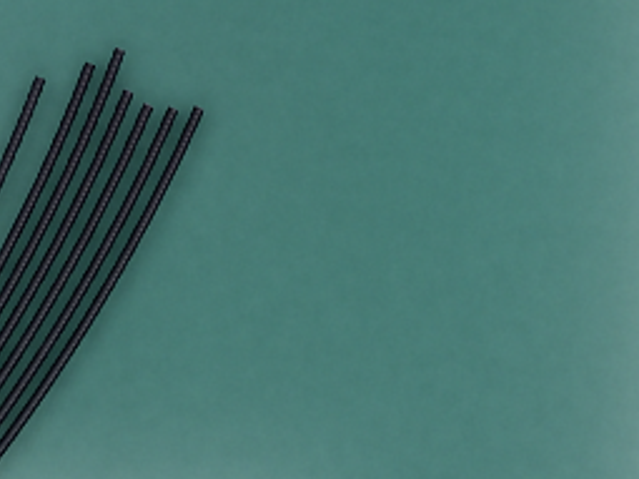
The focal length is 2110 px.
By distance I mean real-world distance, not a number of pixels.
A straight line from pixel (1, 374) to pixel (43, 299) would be 0.033 metres long.
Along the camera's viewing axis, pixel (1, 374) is 0.812 metres out.
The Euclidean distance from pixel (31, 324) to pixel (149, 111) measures 0.095 metres.
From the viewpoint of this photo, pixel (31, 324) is 0.816 metres away.
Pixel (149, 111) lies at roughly 0.830 metres from the camera.
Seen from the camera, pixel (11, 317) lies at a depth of 0.815 metres.
